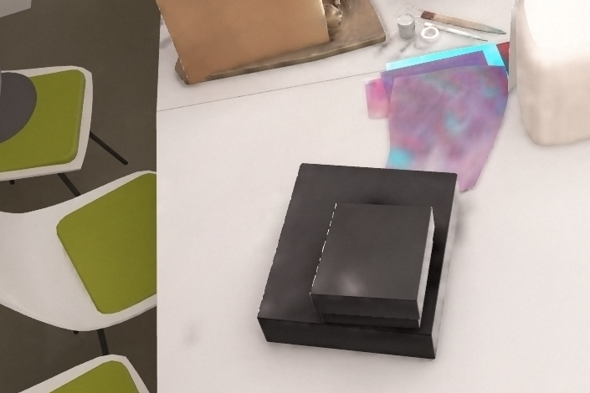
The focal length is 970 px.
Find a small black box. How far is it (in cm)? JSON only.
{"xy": [377, 277], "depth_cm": 184.6}
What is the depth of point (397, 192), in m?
2.12
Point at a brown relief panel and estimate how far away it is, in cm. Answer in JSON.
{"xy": [247, 0], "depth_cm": 240.2}
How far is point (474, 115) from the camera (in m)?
2.35
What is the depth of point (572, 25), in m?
2.11
